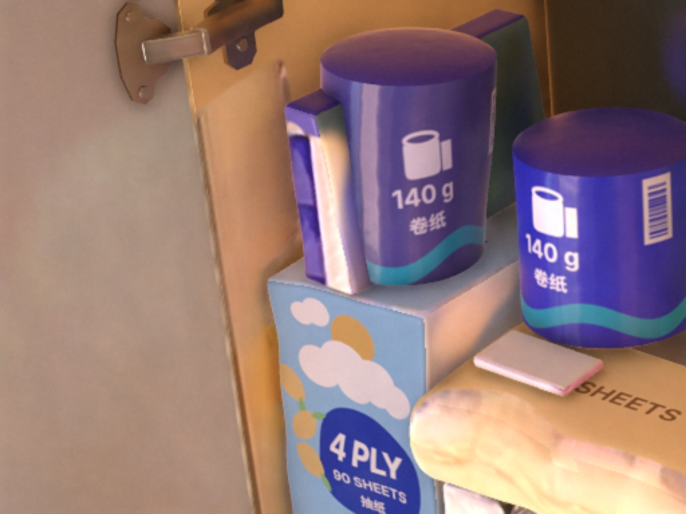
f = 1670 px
the purple blue paper roll at [418, 202] depth value (inches): 38
point-to-point distance the small white slab at [524, 359]–the slim purple white pack at [327, 142] (inches): 7
viewer distance to the small white slab at [524, 359] (inches): 38
lens-to-point [383, 443] distance (inches): 40
3D dist point [627, 299] to the purple blue paper roll at [418, 202] (inches): 5
the slim purple white pack at [327, 142] distance from lens (inches): 38
point [621, 190] observed depth (inches): 37
